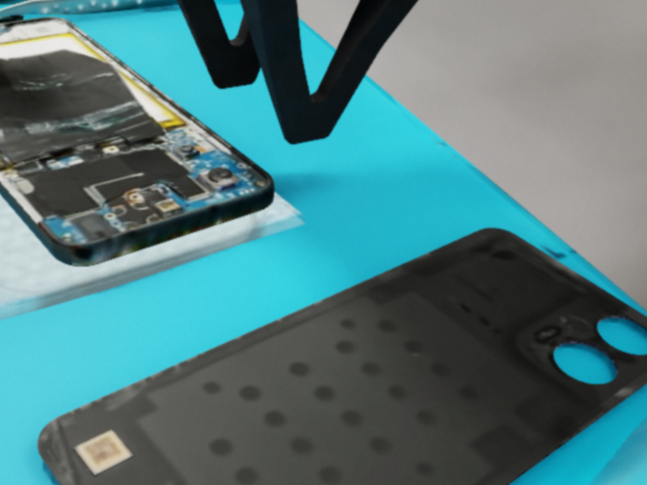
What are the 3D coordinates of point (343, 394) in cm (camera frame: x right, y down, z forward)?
(0.5, 3.9, 21.2)

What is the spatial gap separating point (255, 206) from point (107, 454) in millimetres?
104

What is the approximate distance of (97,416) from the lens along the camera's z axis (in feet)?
0.650

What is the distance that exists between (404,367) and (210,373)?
0.051 meters

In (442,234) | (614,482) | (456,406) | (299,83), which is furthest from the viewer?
(442,234)

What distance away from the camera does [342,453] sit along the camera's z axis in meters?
0.196

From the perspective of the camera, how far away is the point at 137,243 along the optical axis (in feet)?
0.810

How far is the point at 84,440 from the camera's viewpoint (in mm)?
192

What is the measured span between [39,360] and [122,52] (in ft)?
0.666

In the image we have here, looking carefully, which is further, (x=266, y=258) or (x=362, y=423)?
(x=266, y=258)

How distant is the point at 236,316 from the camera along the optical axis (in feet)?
0.778

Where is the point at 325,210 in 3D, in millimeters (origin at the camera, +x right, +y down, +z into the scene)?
(1, -11, 288)

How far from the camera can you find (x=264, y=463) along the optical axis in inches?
7.54

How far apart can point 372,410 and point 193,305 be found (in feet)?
0.206

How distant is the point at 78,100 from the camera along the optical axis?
300 mm

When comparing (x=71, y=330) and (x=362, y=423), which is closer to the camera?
(x=362, y=423)

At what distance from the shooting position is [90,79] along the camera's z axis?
0.307 metres
